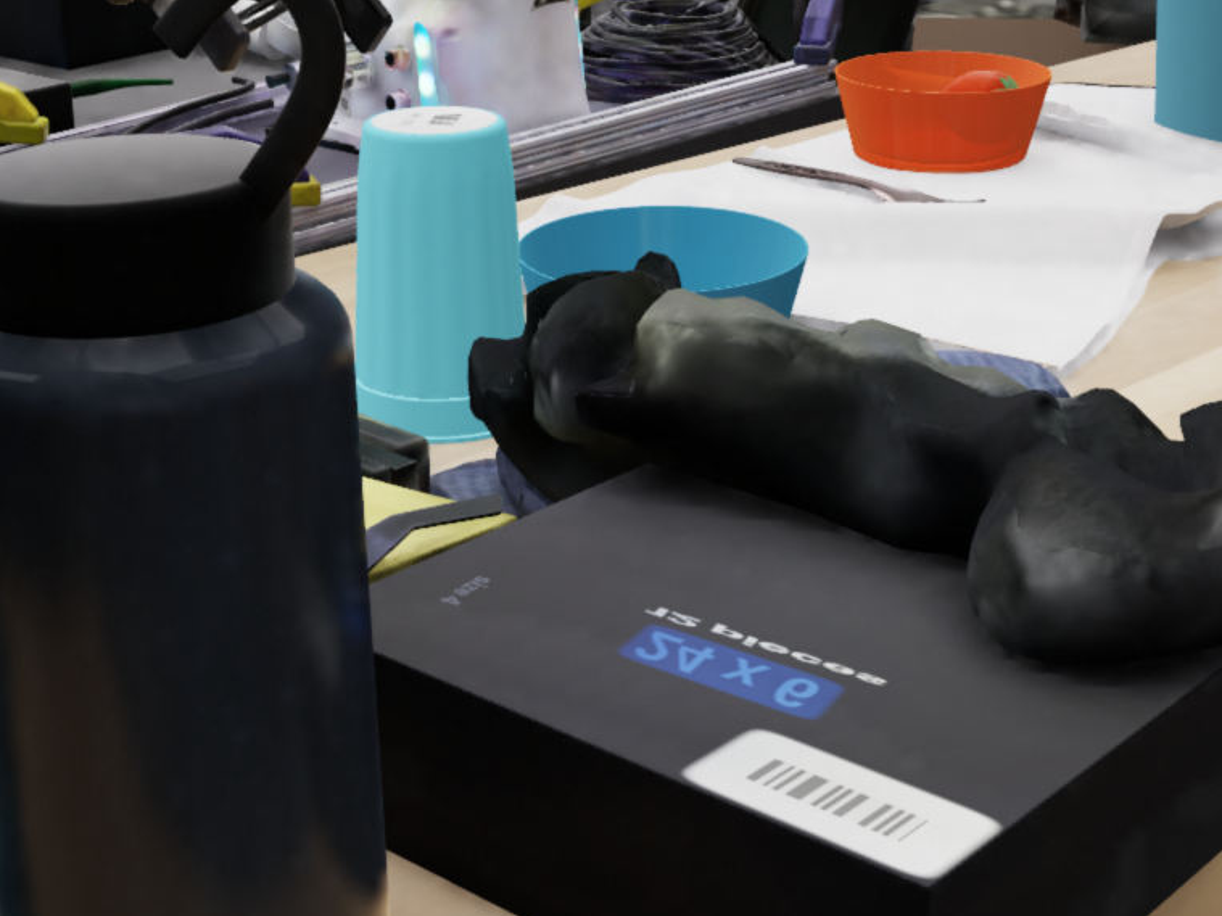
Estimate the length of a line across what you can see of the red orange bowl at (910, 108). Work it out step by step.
Physical size ≈ 10.6 cm
Edges: (844, 112), (1040, 112)
Apparent size = 1040 - 844 = 196 px
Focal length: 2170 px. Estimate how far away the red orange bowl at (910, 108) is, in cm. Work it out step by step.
Depth = focal length × physical size / apparent size = 2170 × 10.6 / 196 = 117.4 cm
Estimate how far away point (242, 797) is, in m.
0.425
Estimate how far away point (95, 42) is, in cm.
175.9
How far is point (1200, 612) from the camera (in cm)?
50.7
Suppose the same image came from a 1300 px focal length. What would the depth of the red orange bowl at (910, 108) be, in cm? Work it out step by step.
Depth = focal length × physical size / apparent size = 1300 × 10.6 / 196 = 70.3 cm
